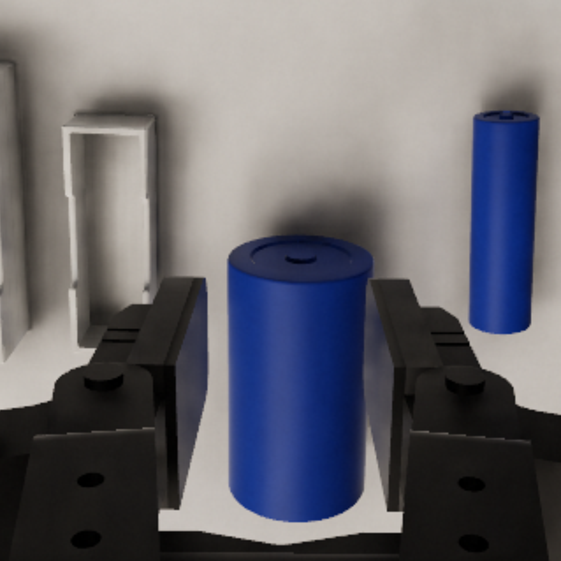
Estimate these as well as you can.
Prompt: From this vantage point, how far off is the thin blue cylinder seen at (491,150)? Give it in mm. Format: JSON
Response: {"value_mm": 203}

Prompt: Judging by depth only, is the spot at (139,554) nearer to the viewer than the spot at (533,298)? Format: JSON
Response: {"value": true}

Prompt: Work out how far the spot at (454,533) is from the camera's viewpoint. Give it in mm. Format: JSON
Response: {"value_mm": 80}

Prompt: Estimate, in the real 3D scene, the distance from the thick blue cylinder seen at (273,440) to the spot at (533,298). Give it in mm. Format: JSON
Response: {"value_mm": 73}

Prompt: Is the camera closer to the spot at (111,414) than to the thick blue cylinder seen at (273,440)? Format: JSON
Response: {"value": true}

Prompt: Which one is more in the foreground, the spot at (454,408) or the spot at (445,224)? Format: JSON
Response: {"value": "spot at (454,408)"}

